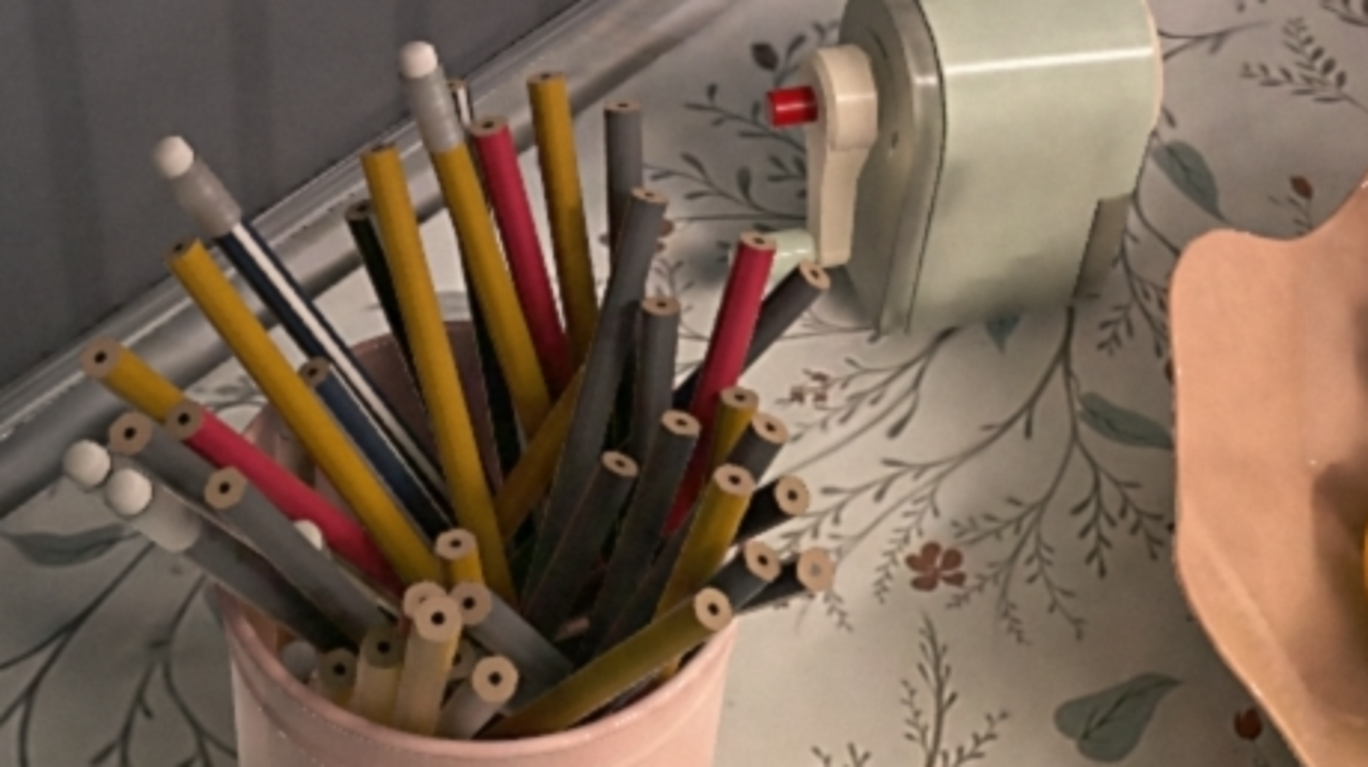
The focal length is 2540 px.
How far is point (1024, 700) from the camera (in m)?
0.572
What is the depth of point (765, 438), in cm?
41.0
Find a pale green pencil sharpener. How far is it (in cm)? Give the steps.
Pixel: (997, 173)
Edge pixels: (809, 167), (1156, 120)
Apparent size = sqrt((1156 - 809)**2 + (167 - 120)**2) = 350 px
Physical size ~ 8.5 cm
Depth = focal length * physical size / apparent size = 2540 * 8.5 / 350 = 61.7 cm
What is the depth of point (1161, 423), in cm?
63.6
